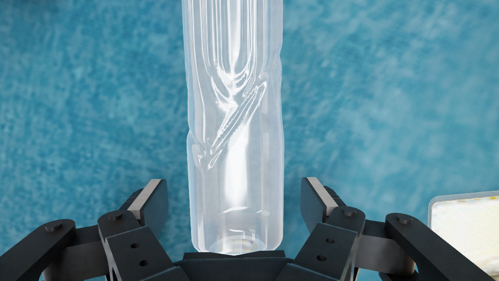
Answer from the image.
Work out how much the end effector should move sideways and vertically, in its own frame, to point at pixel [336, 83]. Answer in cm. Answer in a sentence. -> To center pixel [336, 83] on the tool axis, the gripper moves 6.4cm to the right and 5.7cm up.
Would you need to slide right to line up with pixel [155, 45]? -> no
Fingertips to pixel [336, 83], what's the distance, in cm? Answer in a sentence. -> The gap from the gripper tips to pixel [336, 83] is around 9.2cm.
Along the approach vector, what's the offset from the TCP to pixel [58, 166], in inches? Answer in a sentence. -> Only counting the approach direction, pixel [58, 166] is forward of the fingertip plane by 1.2in.
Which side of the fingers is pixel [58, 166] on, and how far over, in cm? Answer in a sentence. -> To line the gripper up with pixel [58, 166], it needs to move 11.0cm to the left.
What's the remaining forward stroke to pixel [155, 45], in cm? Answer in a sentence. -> The gripper's remaining advance to be level with pixel [155, 45] is 3.5cm.
